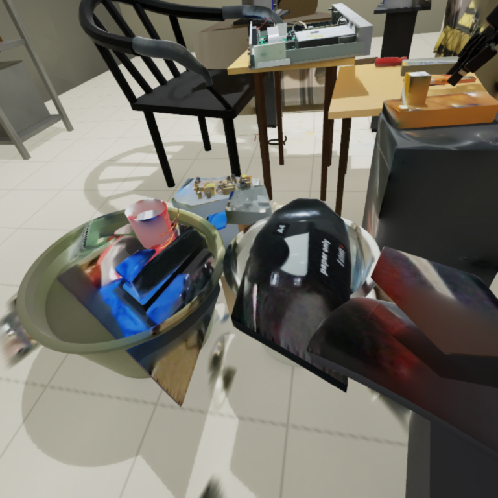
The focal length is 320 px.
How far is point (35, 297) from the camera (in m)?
0.697
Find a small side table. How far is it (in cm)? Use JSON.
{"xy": [371, 92], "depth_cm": 89.5}
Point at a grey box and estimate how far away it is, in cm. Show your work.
Pixel: (253, 201)
Edges: (226, 203), (270, 203)
Size in pixels = 270 - 226 = 44 px
True size ≈ 11.0 cm
Depth = focal length * true size / size in pixels = 320 * 11.0 / 44 = 80.0 cm
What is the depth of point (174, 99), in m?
1.158
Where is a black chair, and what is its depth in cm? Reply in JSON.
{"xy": [224, 91], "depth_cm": 116.5}
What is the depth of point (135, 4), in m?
1.250
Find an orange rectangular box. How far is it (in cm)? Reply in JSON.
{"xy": [447, 107], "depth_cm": 66.9}
